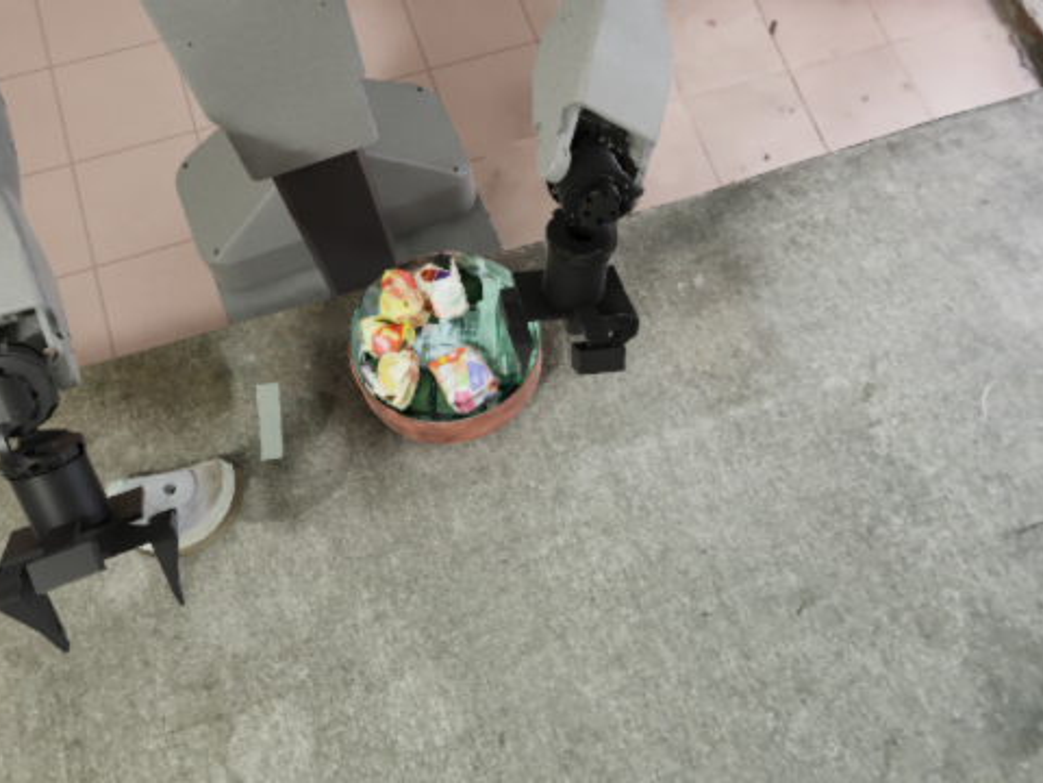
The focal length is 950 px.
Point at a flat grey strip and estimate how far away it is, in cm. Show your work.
Pixel: (270, 442)
Edge pixels: (267, 385), (272, 458)
Apparent size = √((272 - 267)² + (458 - 385)²) = 73 px
Real size ≈ 9.3 cm
Depth = focal length · real size / apparent size = 950 · 9.3 / 73 = 121.0 cm
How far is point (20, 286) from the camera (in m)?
0.72
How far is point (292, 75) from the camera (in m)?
1.05
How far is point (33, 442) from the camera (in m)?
0.76
